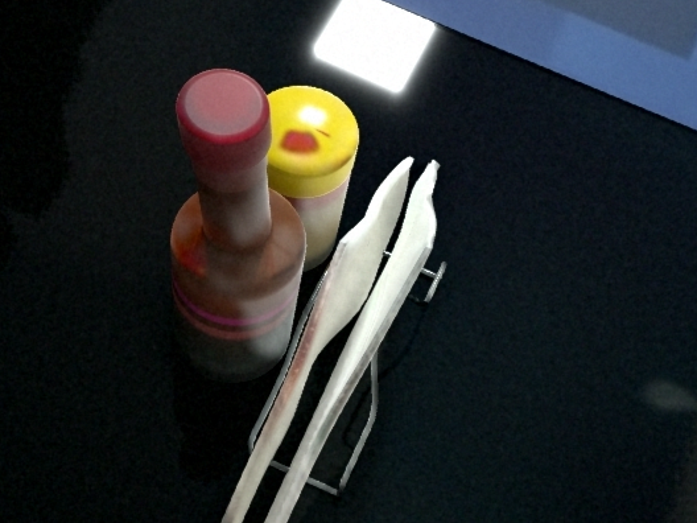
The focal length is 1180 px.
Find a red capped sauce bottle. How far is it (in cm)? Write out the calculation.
Pixel: (221, 295)
Edges: (171, 278), (300, 275)
Size in the image = √((300 − 171)² + (278 − 275)²) = 129 px
Actual size ≈ 4.6 cm
Distance from the camera = focal length × actual size ÷ size in the image = 1180 × 4.6 ÷ 129 = 42.1 cm
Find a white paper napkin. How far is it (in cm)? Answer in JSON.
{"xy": [349, 287], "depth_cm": 44.9}
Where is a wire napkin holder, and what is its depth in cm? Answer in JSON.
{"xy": [272, 395], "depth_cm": 44.7}
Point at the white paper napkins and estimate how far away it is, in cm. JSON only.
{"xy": [407, 248], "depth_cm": 44.0}
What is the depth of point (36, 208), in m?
0.492
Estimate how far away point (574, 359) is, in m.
0.503
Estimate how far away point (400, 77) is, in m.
0.560
